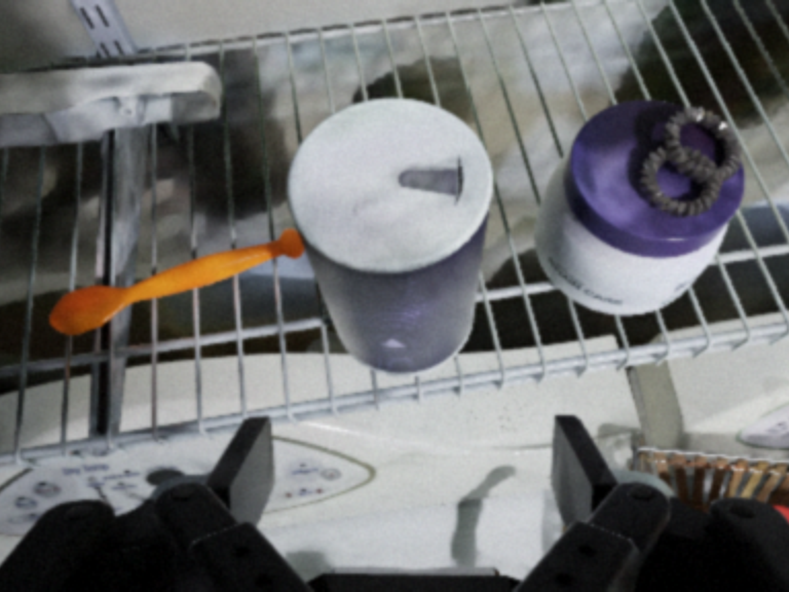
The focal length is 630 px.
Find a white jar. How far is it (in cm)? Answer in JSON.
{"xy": [578, 278], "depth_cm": 35.5}
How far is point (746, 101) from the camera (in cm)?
71.4
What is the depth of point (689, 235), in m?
0.306
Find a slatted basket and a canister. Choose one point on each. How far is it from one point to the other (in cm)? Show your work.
Slatted basket: at (787, 486), depth ≈ 56.3 cm
Canister: at (360, 212), depth ≈ 25.0 cm
Offset in the image plane ≈ 41.4 cm
Depth offset = 56.3 − 25.0 = 31.3 cm
Straight-line distance = √(offset in the image plane² + depth offset²) = √(41.4² + 31.3²) = 51.9 cm
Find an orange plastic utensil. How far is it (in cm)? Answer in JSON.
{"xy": [85, 309], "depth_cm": 37.6}
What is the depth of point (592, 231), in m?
0.324
